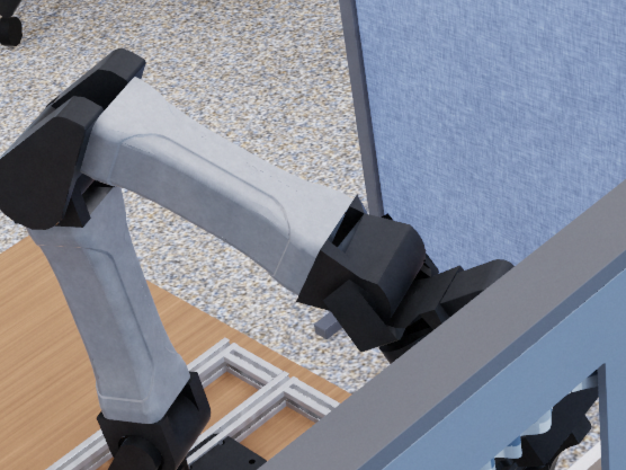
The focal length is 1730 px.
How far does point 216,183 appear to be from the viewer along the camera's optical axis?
3.912 ft

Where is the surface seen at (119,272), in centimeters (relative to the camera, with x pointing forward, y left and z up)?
(130.9, 14.6, -2.8)

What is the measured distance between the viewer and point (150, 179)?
121.2 cm

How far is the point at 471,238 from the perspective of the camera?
7.730ft

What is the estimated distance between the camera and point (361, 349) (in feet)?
3.96

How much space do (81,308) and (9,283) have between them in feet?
1.65

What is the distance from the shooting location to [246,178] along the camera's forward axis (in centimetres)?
119.8

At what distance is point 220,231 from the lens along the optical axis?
3.991 feet

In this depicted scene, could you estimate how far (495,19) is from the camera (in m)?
2.10

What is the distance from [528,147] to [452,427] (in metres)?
1.38

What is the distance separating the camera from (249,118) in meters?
2.99

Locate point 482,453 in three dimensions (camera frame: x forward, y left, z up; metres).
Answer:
(0.849, -0.083, -0.107)

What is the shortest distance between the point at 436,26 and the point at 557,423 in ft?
3.56

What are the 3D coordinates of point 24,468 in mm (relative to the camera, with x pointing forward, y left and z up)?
(1582, 266, -215)

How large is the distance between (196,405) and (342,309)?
26.5cm

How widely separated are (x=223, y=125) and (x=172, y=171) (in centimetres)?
179.3

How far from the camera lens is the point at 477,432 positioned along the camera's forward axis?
839 millimetres
